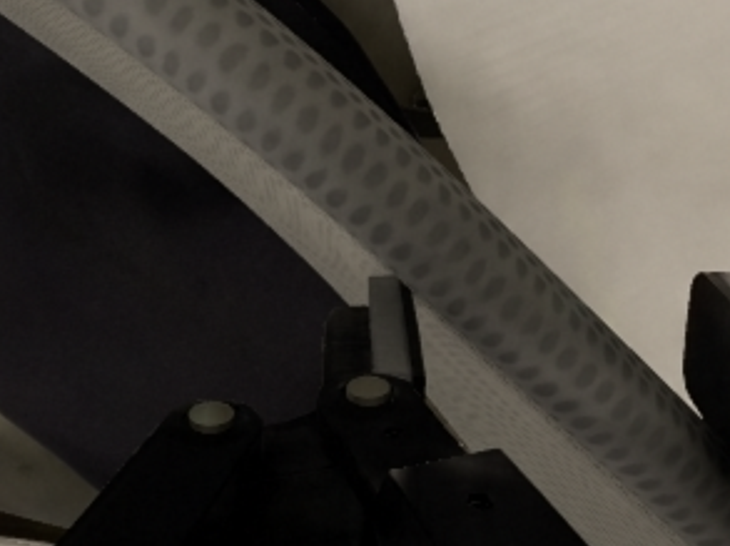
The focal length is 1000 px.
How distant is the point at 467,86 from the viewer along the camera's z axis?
454 mm

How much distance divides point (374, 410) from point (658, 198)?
1.284ft

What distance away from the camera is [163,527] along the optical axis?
0.096 meters

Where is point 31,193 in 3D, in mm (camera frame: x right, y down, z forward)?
(-258, -61, 754)

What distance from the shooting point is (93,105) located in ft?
2.382

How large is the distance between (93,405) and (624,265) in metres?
0.510

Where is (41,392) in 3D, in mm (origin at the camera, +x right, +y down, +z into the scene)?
(-277, 102, 842)

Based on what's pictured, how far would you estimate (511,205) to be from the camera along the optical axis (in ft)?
1.573

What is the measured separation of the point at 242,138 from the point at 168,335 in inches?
27.66

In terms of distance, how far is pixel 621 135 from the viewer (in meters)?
0.467

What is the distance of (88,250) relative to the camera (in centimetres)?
77.8

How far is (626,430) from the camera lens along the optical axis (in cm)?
13.8

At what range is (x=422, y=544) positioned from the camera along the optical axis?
90 millimetres

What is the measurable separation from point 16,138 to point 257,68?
26.31 inches

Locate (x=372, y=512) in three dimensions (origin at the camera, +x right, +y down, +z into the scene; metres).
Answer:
(0.001, 0.024, 0.104)

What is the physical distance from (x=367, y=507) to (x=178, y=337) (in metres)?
0.719

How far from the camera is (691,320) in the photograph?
0.540ft
